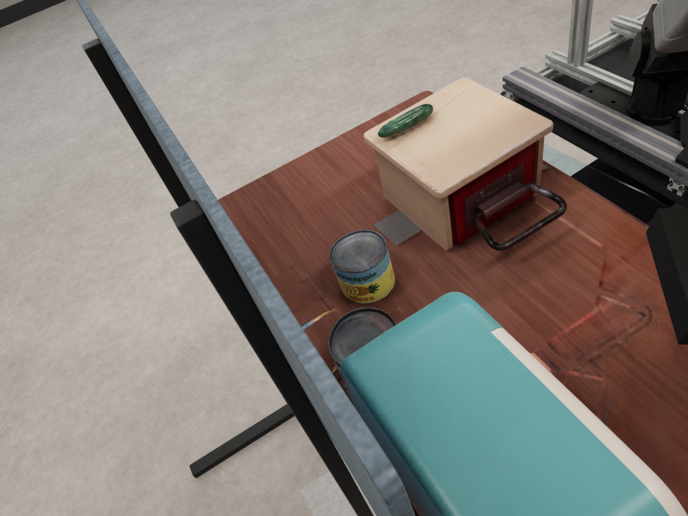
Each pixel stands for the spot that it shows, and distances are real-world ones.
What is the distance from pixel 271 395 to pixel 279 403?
3.5 cm

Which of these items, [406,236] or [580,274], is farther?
[406,236]

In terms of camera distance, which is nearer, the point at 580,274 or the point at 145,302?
the point at 580,274

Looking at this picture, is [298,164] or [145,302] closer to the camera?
[298,164]

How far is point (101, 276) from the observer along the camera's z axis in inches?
70.69

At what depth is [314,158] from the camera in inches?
32.05

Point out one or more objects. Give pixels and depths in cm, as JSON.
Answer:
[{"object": "green cucumber", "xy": [406, 120], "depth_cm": 61.6}, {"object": "light wooden box", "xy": [488, 128], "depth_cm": 59.7}]

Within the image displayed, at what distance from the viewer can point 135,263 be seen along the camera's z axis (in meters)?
1.80

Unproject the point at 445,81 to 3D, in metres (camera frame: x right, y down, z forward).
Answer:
(0.402, -0.697, 2.127)

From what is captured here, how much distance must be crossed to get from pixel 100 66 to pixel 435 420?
1.896 ft

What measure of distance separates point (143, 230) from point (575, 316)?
167.3 cm

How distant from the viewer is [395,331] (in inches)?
15.47

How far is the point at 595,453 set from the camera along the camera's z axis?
30.4 centimetres

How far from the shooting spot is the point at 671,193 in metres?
0.65

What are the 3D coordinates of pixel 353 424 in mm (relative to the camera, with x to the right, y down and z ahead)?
(3, 62, 199)

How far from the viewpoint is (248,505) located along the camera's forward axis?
1.18 metres

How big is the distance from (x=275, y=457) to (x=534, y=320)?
86.7 centimetres

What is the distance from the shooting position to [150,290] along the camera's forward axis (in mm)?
1698
